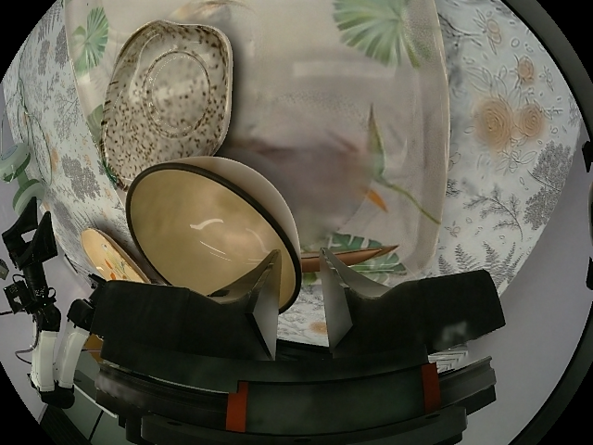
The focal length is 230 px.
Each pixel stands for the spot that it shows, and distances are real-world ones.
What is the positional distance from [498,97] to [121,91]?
0.29 m

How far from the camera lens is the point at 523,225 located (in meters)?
0.14

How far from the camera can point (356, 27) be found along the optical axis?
0.301 feet

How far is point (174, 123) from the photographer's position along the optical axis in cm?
14.5

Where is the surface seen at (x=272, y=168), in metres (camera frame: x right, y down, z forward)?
(-0.017, -0.039, 0.159)

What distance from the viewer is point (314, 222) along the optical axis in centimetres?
17.9

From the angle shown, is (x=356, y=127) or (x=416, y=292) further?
(x=356, y=127)

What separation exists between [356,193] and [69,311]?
2.372 ft

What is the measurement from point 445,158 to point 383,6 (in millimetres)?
99

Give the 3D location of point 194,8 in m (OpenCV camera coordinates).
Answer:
(-0.070, -0.147, 0.093)

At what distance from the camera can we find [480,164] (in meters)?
0.12

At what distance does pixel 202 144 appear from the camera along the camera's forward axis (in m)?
0.15

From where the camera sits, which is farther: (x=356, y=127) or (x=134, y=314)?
(x=356, y=127)

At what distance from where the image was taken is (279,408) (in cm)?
2.3

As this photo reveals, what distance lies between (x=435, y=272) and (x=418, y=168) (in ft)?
0.39

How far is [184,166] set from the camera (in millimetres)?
92

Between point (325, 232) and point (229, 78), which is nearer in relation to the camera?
point (229, 78)
